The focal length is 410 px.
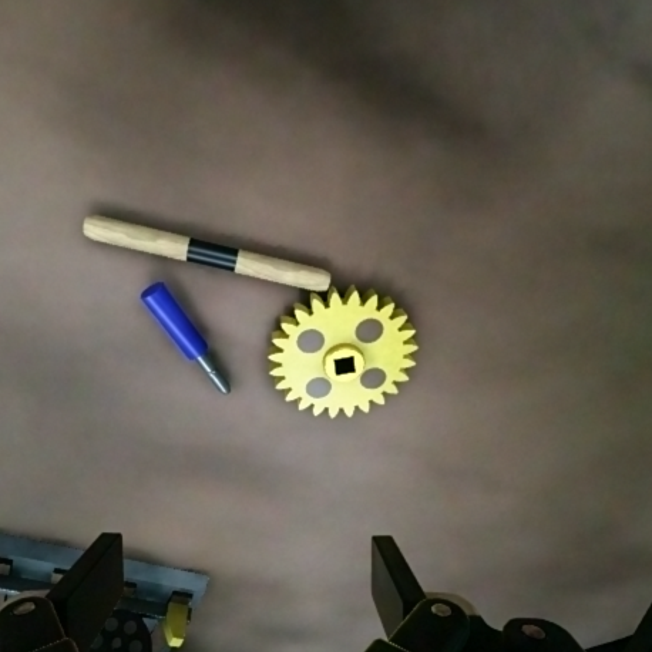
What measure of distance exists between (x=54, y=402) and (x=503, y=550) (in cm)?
34.2

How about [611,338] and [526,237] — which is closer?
[526,237]

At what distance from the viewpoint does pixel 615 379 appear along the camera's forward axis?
0.852ft

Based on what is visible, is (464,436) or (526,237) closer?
(526,237)

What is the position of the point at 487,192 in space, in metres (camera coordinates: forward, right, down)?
(0.196, 0.069, -0.058)

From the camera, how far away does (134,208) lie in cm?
17.5

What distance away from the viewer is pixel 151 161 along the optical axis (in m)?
0.168

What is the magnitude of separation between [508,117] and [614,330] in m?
0.133

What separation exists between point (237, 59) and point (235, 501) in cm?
24.9

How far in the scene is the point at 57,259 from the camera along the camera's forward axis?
0.179 metres

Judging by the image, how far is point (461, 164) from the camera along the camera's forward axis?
0.189 metres

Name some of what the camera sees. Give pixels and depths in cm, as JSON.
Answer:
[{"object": "blue cylinder", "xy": [177, 323], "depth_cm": 18.7}, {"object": "gear", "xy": [322, 363], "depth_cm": 21.0}, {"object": "wooden rod", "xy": [259, 262], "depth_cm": 18.4}]

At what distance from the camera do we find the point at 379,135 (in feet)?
0.584

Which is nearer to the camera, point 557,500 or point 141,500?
point 141,500

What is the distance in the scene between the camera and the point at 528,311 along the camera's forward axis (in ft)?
0.751

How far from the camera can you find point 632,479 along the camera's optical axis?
0.306 metres

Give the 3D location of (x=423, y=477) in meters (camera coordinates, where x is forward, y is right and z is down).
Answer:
(0.280, 0.063, 0.103)

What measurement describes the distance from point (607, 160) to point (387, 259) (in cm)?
9.9
